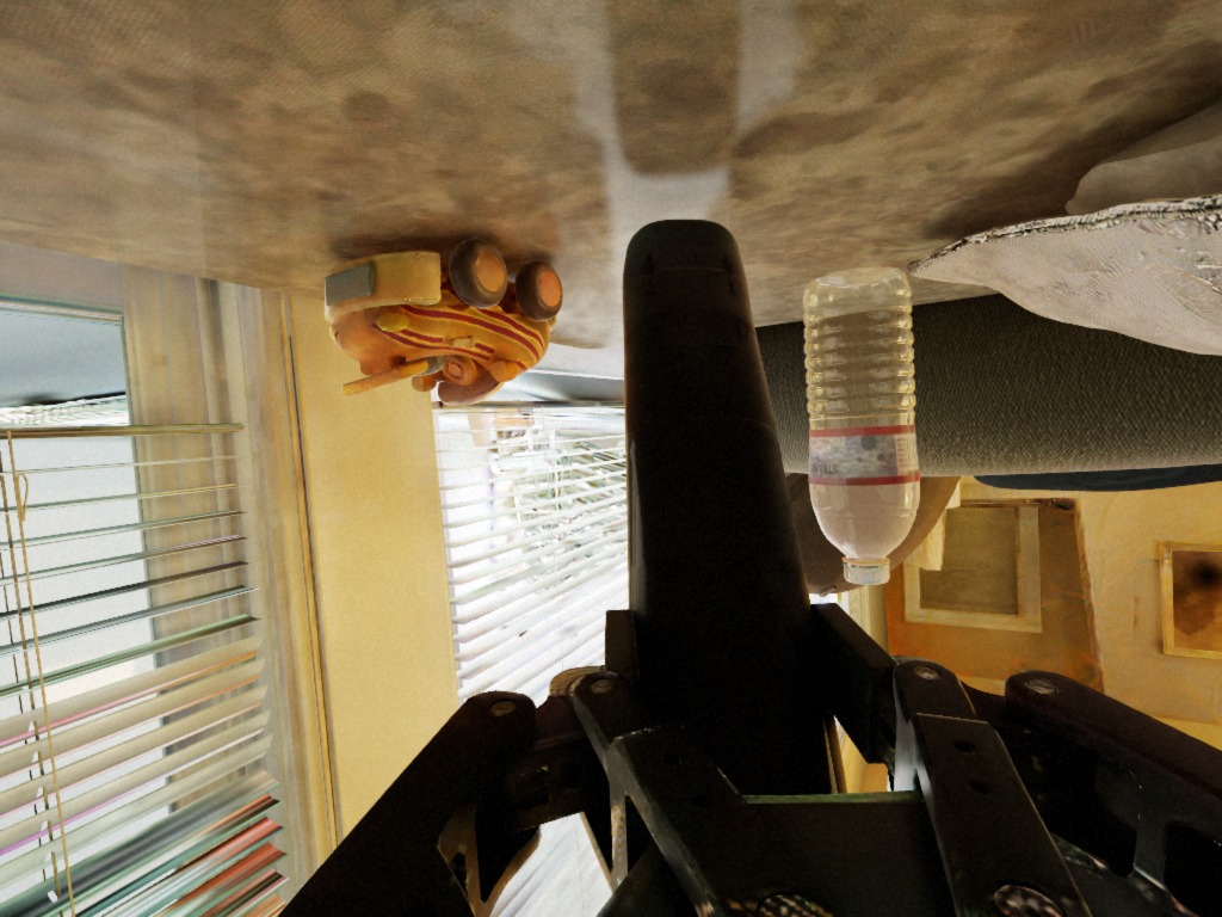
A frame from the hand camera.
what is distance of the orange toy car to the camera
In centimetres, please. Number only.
26.0
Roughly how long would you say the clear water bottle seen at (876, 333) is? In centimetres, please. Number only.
17.9
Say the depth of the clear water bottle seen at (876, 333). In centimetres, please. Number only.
34.9
